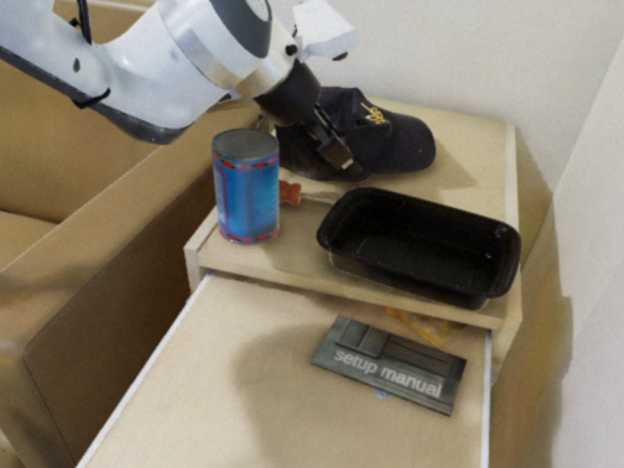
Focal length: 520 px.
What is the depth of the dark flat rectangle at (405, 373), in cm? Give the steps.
Physical size: about 15.2 cm
Opposite edges: (320, 343), (457, 391)
Size in the image = sqrt((457 - 320)^2 + (391 - 343)^2) = 145 px
Distance = focal length * physical size / size in the image = 520 * 15.2 / 145 = 54.5 cm
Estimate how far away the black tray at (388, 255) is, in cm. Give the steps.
Physical size: about 22.3 cm
Opposite edges: (324, 218), (516, 275)
Size in the image = sqrt((516 - 324)^2 + (275 - 218)^2) = 200 px
Distance = focal length * physical size / size in the image = 520 * 22.3 / 200 = 58.0 cm
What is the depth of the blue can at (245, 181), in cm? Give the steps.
Physical size: about 13.3 cm
Opposite edges: (245, 127), (245, 244)
Size in the image = 244 - 127 = 117 px
Distance = focal length * physical size / size in the image = 520 * 13.3 / 117 = 59.1 cm
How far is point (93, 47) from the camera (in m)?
0.44
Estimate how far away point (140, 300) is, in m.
0.73
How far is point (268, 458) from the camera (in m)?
0.46
